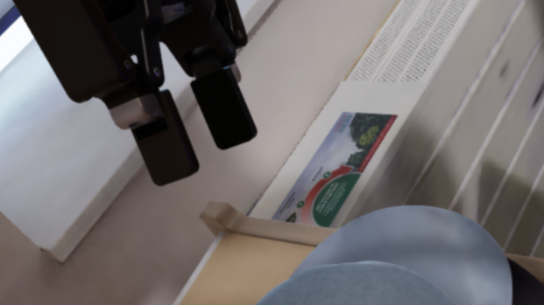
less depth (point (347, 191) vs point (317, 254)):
point (317, 254)
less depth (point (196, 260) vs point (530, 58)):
point (196, 260)
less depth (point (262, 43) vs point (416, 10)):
point (262, 43)
